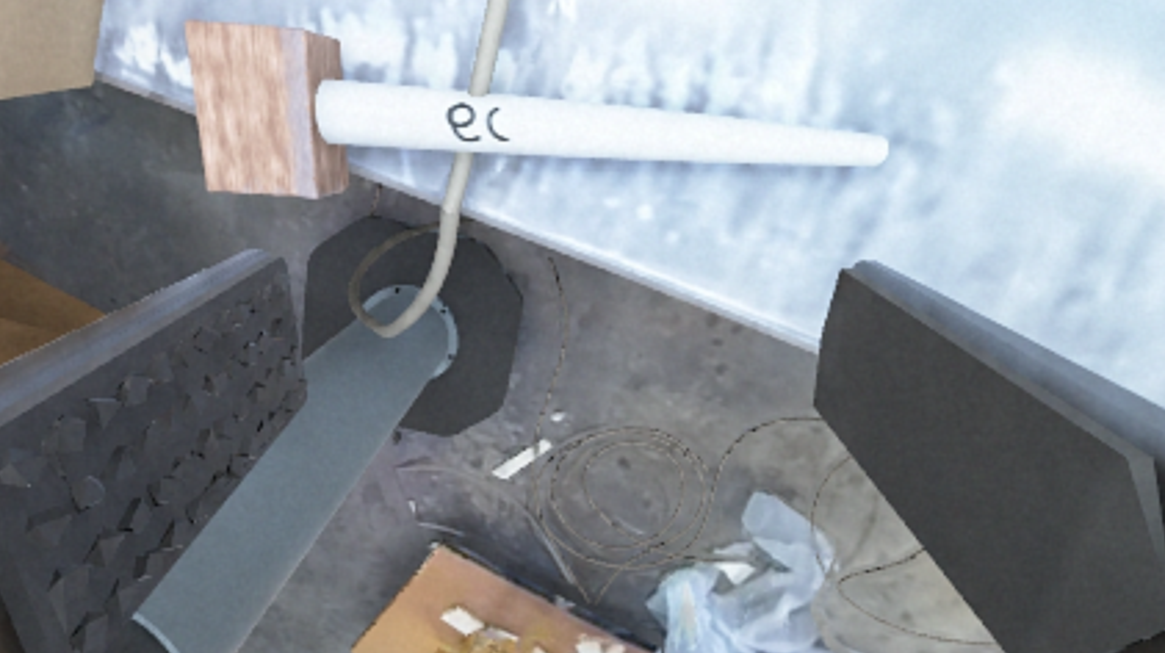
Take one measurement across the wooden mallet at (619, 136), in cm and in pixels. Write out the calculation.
True size ≈ 38.4 cm
Edge pixels: (196, 104), (885, 157)
Apparent size = √((885 - 196)² + (157 - 104)²) = 691 px
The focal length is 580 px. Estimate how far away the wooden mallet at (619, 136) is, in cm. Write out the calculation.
Depth = focal length · true size / apparent size = 580 · 38.4 / 691 = 32.2 cm
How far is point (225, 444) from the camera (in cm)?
7.2
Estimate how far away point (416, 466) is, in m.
1.346
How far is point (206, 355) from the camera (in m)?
0.068
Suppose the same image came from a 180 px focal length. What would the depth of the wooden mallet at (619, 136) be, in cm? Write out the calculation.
Depth = focal length · true size / apparent size = 180 · 38.4 / 691 = 10.0 cm
